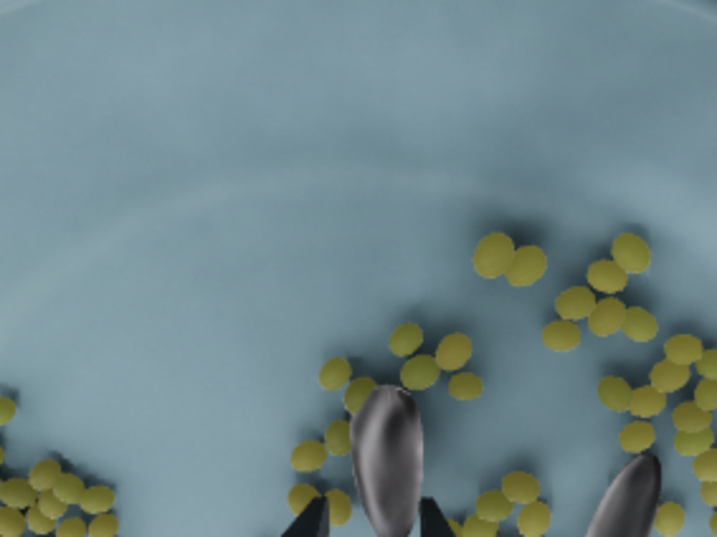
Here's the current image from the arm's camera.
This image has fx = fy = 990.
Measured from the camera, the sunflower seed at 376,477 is 0.135 m away.
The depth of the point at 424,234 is 0.121 m.
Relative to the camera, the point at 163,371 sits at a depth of 0.134 m.
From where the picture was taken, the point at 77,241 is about 0.123 m away.
